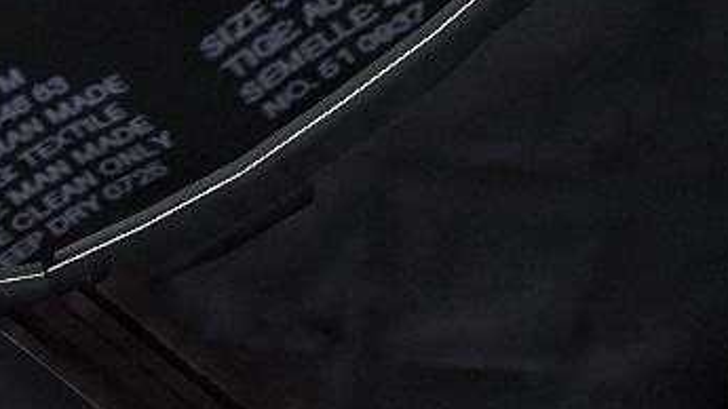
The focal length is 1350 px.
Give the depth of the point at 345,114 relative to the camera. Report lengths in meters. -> 0.079
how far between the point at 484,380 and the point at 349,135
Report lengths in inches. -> 1.0
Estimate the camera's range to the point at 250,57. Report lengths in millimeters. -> 135
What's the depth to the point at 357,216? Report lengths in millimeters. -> 83
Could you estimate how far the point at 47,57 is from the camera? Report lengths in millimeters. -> 133
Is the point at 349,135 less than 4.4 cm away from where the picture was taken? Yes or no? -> No.
